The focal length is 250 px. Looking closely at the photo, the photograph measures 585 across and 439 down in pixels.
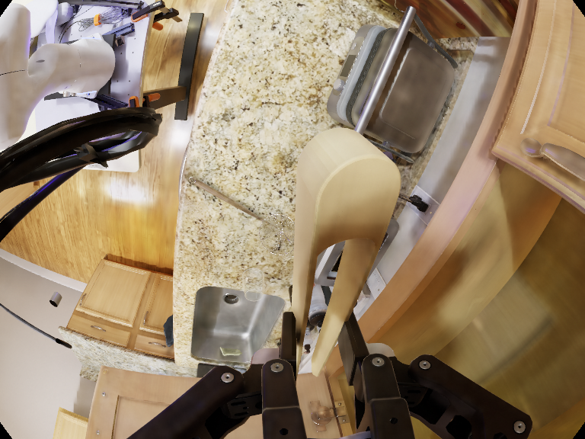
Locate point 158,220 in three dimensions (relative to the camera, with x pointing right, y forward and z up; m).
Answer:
(-1.033, 1.692, -0.009)

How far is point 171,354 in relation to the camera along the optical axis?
131.3 cm

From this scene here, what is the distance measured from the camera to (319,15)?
1.546ft

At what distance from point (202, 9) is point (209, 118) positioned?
3.583 ft

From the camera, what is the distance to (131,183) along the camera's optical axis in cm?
149.5

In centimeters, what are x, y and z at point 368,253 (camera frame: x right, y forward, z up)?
(2.6, 8.0, -1.2)

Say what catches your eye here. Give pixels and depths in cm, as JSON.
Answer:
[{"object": "cabinet door", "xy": [123, 297], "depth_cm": 149.6}, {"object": "drinking glass", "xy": [250, 281], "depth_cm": 82.8}, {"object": "drawer", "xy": [110, 332], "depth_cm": 121.4}, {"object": "light wooden utensil", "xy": [346, 179], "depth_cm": 5.5}]

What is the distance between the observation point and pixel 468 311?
358mm

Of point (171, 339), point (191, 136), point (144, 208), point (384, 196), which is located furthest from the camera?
point (144, 208)

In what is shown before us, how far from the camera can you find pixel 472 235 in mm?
238

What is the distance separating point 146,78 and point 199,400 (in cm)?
167.9

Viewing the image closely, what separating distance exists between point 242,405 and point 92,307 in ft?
6.46

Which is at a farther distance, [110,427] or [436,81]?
[436,81]

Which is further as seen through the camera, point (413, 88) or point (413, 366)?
point (413, 88)

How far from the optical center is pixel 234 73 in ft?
1.74

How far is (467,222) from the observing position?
0.22 m

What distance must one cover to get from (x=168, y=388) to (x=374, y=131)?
26.47 inches

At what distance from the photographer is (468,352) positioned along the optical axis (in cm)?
37.5
